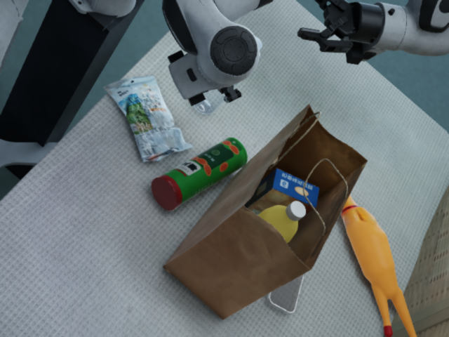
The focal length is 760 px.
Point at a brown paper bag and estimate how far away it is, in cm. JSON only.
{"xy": [220, 272], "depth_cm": 132.8}
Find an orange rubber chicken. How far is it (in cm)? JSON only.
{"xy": [361, 241], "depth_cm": 159.4}
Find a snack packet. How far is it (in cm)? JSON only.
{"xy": [155, 120], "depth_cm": 152.2}
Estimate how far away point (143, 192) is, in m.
1.463
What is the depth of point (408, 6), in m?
1.488
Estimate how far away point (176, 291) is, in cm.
139.8
